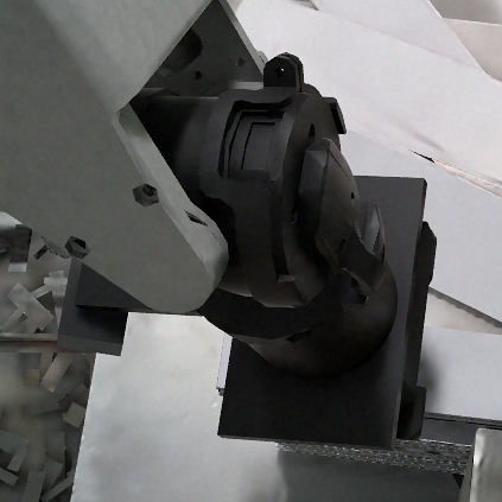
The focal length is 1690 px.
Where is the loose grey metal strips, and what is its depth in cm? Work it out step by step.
Position in the image: (478, 128)
Endpoints: (397, 144), (431, 53)
Size in the image = √((431 - 397)² + (144 - 53)²) = 97 px
True size ≈ 5.1 cm
Distance from the camera = focal length × true size / size in the image = 1690 × 5.1 / 97 = 88.9 cm
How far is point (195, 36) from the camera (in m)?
0.53
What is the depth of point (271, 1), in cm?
85.8
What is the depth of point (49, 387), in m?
1.54
